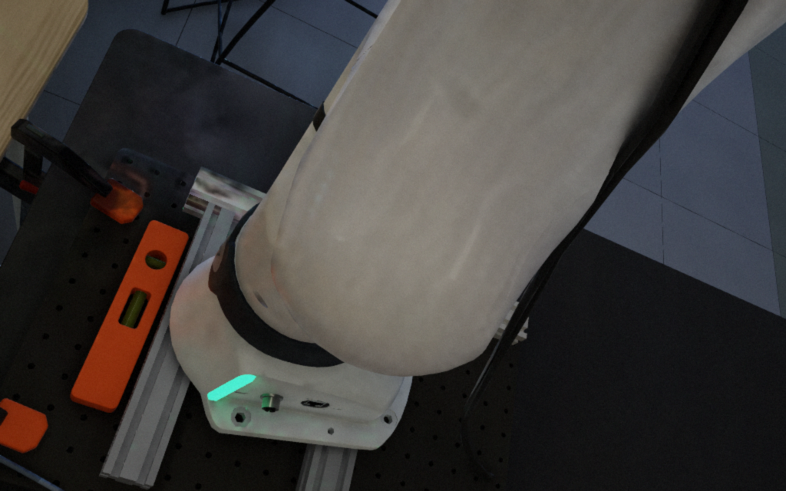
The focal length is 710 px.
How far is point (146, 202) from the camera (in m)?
0.644
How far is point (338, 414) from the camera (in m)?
0.597
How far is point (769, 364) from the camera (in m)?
0.972
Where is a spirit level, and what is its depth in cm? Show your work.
Pixel: (107, 367)
Endpoints: (90, 407), (168, 225)
Size in pixels = √((168 - 90)² + (407 - 225)²) = 198 px
Real size ≈ 16.6 cm
Distance = focal length · real size / size in pixels = 710 · 16.6 / 198 = 59.5 cm
